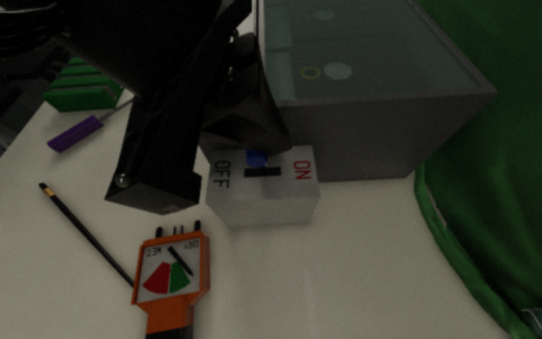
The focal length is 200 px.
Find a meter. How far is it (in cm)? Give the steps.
Pixel: (162, 288)
Edge pixels: (134, 279), (210, 279)
Size in pixels = 210 - 134 = 76 px
Actual size ≈ 7.8 cm
Depth = focal length × actual size / size in pixels = 200 × 7.8 / 76 = 20.5 cm
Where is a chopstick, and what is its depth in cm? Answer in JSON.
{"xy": [62, 210], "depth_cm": 28.0}
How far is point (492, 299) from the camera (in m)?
0.200
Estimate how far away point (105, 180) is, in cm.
31.0
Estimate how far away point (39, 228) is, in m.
0.277
